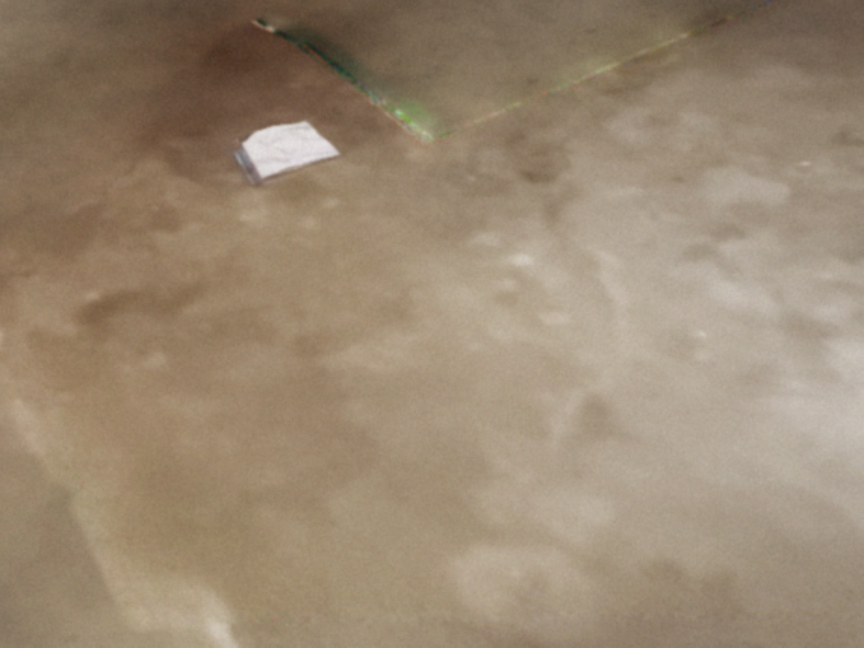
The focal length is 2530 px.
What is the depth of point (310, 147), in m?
1.910
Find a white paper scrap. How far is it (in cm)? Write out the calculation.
Pixel: (288, 150)
Opposite edges: (248, 158), (322, 136)
Size in the image = sqrt((322 - 248)^2 + (158 - 136)^2) = 77 px
Real size ≈ 6.0 cm
Depth = focal length * real size / size in the image = 2530 * 6.0 / 77 = 197.1 cm
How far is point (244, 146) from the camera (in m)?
1.917
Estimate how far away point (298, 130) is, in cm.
192.4
